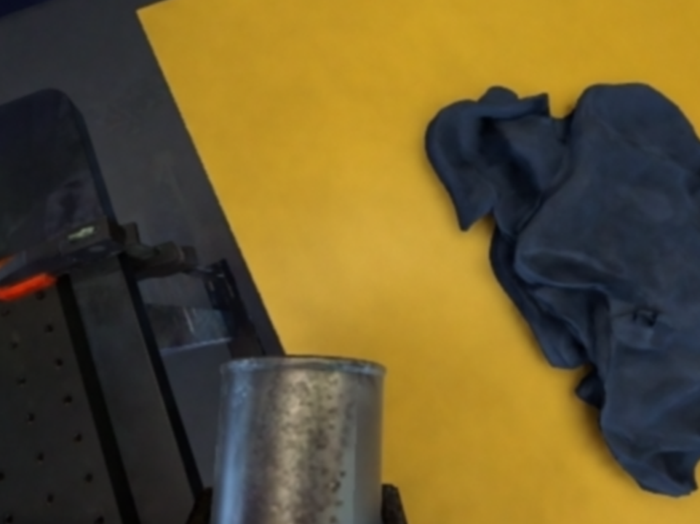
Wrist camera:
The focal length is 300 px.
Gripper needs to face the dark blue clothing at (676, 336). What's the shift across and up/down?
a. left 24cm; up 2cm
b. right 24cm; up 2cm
b
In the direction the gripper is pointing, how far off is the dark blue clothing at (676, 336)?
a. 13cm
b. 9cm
b
